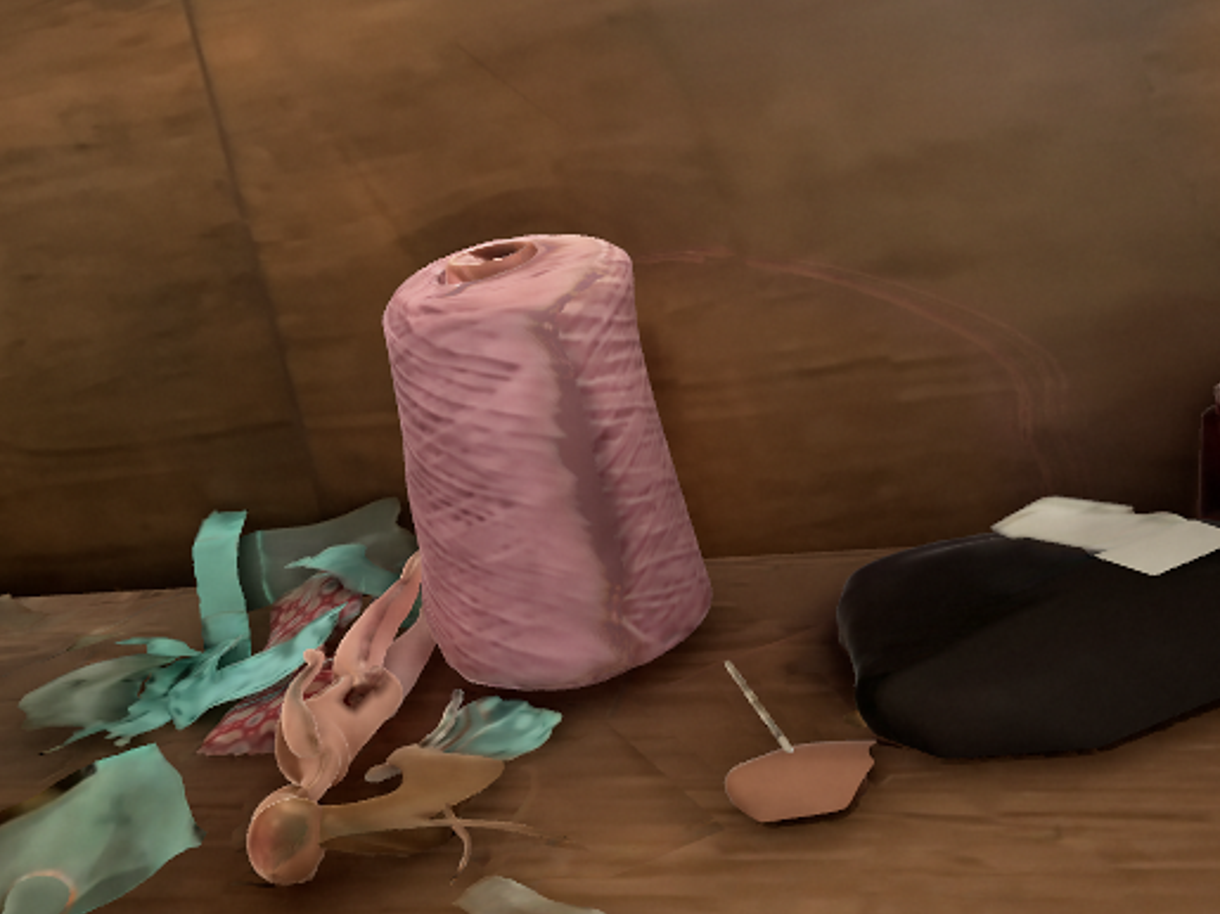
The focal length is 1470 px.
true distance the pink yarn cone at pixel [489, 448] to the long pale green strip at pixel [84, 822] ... 8.3 inches
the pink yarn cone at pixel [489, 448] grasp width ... 4.4 inches
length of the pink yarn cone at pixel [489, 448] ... 7.6 inches
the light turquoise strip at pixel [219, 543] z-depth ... 30.9 inches
